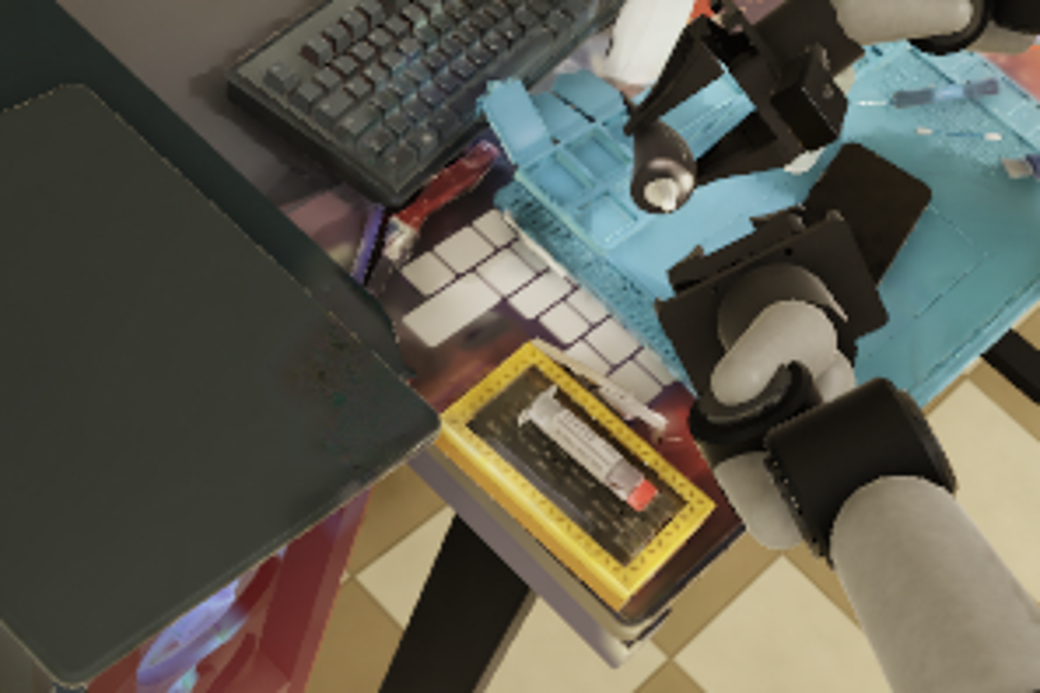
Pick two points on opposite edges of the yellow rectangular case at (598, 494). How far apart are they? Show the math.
Physical size ≈ 15.3 cm
Edges: (478, 385), (668, 559)
Apparent size = √((668 − 478)² + (559 − 385)²) = 258 px
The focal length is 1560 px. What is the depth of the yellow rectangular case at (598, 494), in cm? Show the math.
Depth = focal length × physical size ÷ apparent size = 1560 × 15.3 ÷ 258 = 92.5 cm
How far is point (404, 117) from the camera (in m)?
1.046
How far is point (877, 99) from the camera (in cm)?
122.2
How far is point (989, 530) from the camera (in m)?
1.967
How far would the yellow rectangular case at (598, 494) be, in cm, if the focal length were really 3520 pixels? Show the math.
Depth = focal length × physical size ÷ apparent size = 3520 × 15.3 ÷ 258 = 208.7 cm
